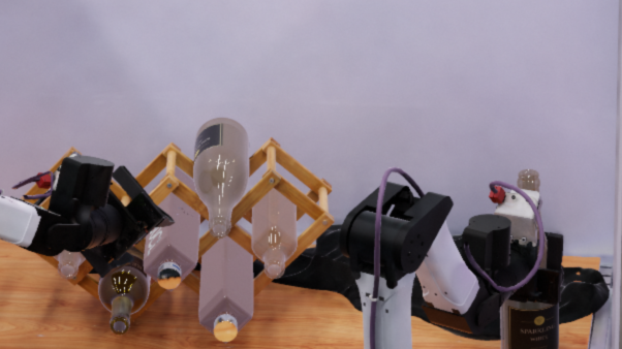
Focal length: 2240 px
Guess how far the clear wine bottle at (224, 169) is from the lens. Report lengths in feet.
10.7 ft
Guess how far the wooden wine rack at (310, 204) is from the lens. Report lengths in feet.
10.9 ft
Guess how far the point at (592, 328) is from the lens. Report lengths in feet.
11.1 ft
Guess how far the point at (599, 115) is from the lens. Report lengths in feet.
11.4 ft
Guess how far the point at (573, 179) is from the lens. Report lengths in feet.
11.5 ft
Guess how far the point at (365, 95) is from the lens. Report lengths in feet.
11.5 ft
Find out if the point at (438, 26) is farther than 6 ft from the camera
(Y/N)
Y
